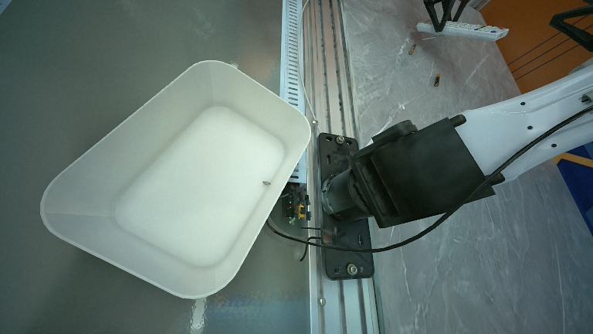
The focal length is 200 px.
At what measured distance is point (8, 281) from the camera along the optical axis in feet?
0.558

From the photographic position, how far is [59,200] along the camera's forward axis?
15.3cm

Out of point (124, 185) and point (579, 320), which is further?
point (579, 320)

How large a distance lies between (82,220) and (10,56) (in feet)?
0.774

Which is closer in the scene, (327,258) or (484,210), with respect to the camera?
(327,258)

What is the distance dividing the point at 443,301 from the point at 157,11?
640mm

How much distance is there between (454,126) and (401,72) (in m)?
0.399

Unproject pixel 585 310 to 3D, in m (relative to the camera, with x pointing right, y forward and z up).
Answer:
(0.595, 0.403, -0.295)

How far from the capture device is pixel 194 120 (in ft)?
0.873

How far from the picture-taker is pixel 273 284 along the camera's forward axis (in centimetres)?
23.6

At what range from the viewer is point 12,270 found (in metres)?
0.173

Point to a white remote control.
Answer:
(496, 32)

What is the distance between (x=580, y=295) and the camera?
41.3 centimetres

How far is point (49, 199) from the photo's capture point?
5.74 inches

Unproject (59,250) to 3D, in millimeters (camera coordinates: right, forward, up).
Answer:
(-226, 186, -80)

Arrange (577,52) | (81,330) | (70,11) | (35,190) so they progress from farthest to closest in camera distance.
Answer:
(577,52), (70,11), (35,190), (81,330)

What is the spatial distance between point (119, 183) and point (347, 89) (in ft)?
1.339

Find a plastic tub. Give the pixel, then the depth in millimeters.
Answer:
(191, 167), 248 millimeters

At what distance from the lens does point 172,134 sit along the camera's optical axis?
0.242 meters
